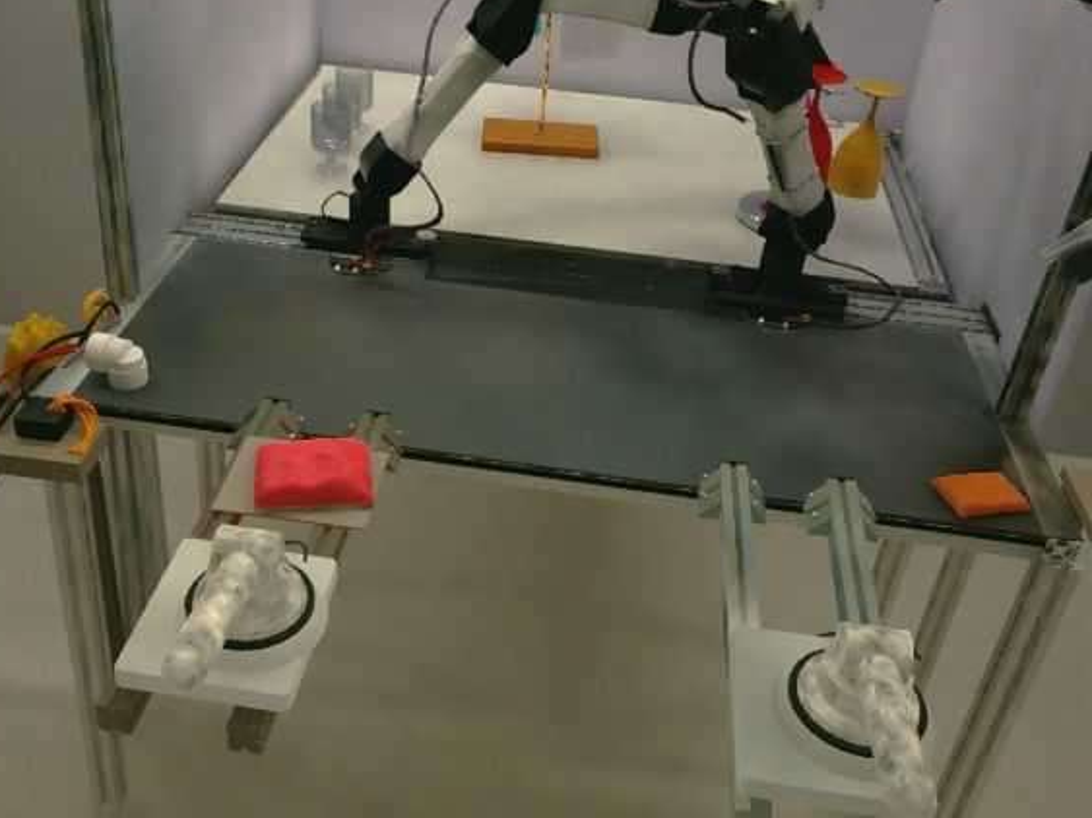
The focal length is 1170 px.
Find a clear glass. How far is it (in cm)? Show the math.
Location: (322, 115)
Opposite edges: (330, 99), (330, 176)
Apparent size = 176 - 99 = 77 px
Actual size ≈ 12.9 cm
Depth = focal length * actual size / apparent size = 1170 * 12.9 / 77 = 196.0 cm
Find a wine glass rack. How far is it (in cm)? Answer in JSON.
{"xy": [538, 130], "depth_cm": 216.0}
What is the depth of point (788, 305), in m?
1.67
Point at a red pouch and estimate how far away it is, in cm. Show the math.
Location: (280, 479)
Opposite edges: (254, 475), (370, 470)
Apparent size = sqrt((370 - 254)^2 + (475 - 470)^2) = 116 px
Actual size ≈ 12.1 cm
Depth = focal length * actual size / apparent size = 1170 * 12.1 / 116 = 122.0 cm
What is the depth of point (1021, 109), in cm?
170.1
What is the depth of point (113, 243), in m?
1.55
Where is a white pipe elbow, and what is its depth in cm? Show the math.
Location: (119, 369)
Opposite edges: (88, 339), (145, 381)
Apparent size = sqrt((145 - 88)^2 + (381 - 339)^2) = 71 px
Actual size ≈ 8.2 cm
Depth = focal length * actual size / apparent size = 1170 * 8.2 / 71 = 135.1 cm
